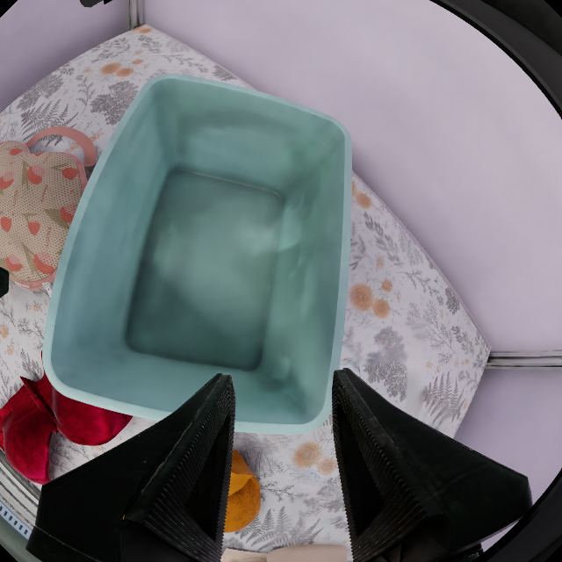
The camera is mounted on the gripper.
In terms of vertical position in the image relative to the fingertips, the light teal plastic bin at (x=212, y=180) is further up.
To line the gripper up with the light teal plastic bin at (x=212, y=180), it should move 9.2 cm left and 7.3 cm up.
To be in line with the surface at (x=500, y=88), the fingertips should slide 24.6 cm right.
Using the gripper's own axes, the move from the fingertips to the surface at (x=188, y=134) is 10.6 cm left, 13.0 cm up and 23.2 cm forward.
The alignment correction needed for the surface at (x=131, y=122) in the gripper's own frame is 12.7 cm left and 13.2 cm up.
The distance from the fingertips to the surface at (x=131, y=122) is 22.9 cm.
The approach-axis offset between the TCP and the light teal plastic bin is 28.6 cm.
